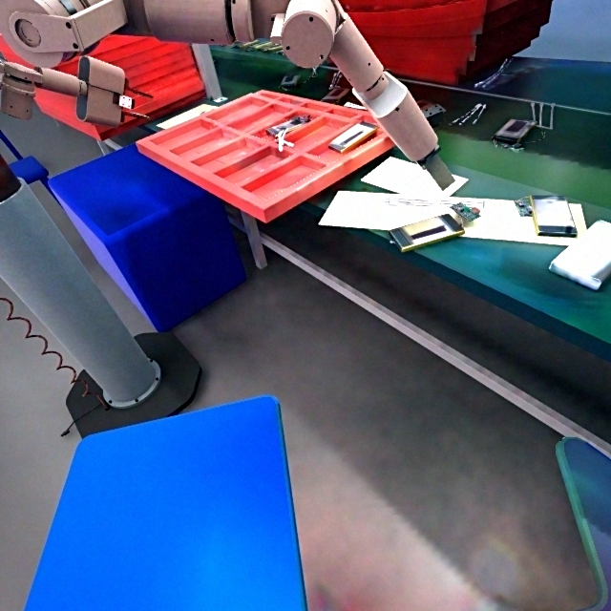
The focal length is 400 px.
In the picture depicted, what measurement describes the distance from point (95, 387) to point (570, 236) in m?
1.519

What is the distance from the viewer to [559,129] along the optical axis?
2.869ft

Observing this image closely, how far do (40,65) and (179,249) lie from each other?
109.5cm

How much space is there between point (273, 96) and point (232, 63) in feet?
2.019

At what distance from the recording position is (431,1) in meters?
1.072

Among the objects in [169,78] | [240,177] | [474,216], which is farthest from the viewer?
[169,78]

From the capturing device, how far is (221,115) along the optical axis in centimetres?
113.8

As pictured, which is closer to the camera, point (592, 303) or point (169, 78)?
point (592, 303)

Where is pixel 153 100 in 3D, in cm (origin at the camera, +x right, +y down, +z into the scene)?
(-48.5, -65.3, 126.2)

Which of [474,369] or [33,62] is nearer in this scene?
[33,62]

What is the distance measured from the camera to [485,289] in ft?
1.923

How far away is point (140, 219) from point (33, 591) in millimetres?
1061

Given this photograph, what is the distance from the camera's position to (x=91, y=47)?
0.464 m

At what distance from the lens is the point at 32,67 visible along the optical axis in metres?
1.214

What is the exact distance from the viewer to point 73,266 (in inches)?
41.72

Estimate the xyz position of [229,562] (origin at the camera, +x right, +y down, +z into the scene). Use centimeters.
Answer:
(-12.7, 43.0, 66.1)

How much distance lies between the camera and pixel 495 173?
784 mm

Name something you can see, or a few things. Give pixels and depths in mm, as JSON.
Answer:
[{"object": "battery pack", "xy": [347, 140], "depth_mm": 877}, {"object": "white pack", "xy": [577, 264], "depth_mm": 555}, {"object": "red tray", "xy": [264, 175], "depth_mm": 811}, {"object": "blue plastic bin", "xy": [188, 228], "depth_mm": 1484}]
